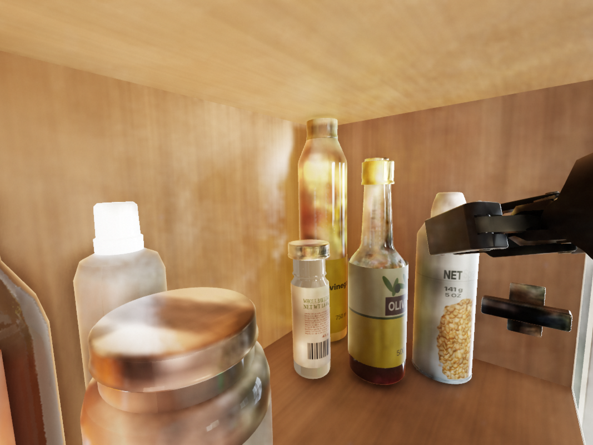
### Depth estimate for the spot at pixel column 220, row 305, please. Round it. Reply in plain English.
Looks like 5 in.

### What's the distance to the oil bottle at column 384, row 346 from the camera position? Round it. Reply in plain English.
Estimated at 11 in.

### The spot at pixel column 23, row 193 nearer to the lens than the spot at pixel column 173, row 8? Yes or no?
No

